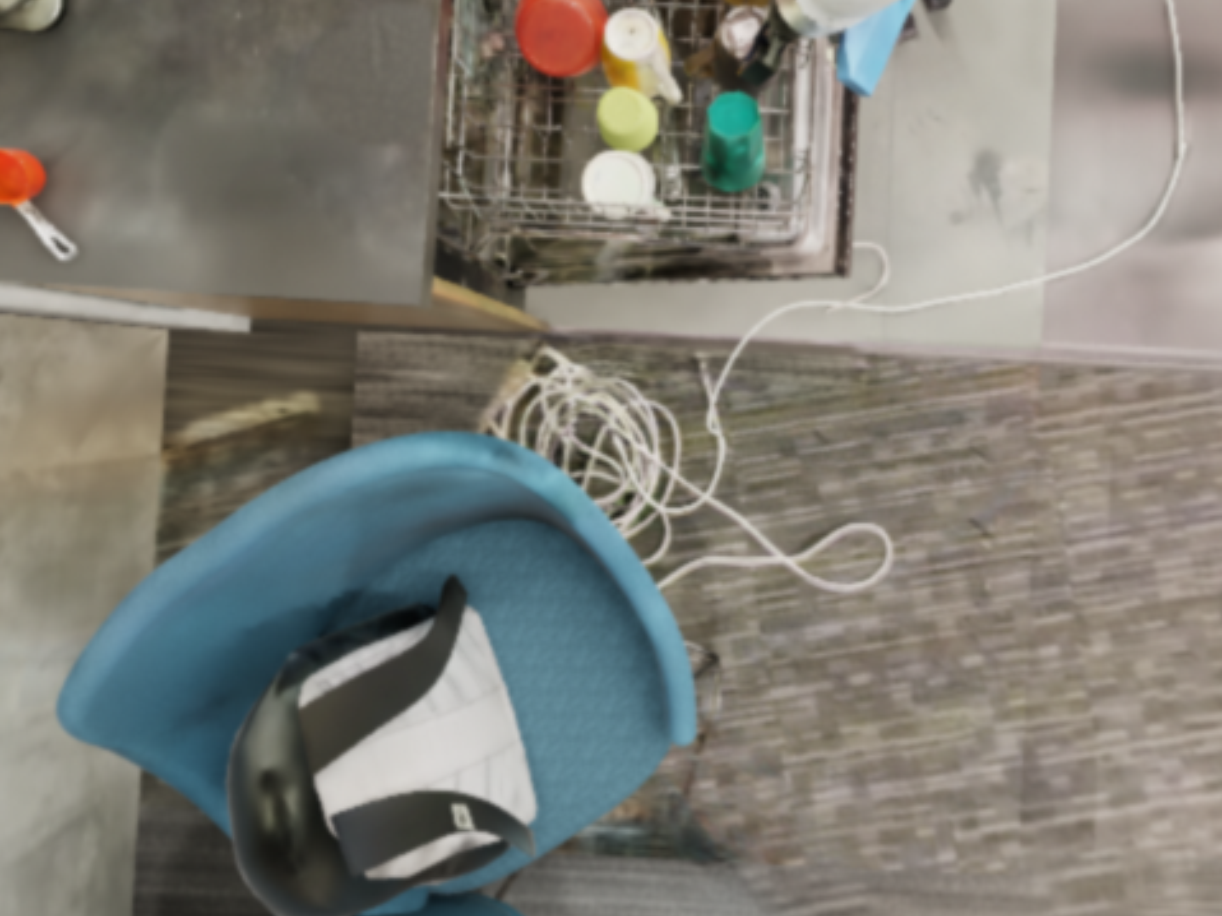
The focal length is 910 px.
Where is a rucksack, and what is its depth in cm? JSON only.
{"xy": [376, 751], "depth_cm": 106.5}
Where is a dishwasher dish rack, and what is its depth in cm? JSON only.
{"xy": [485, 36], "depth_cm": 119.8}
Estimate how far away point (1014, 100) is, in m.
1.809
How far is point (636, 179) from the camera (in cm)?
110.7
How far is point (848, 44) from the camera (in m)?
0.913
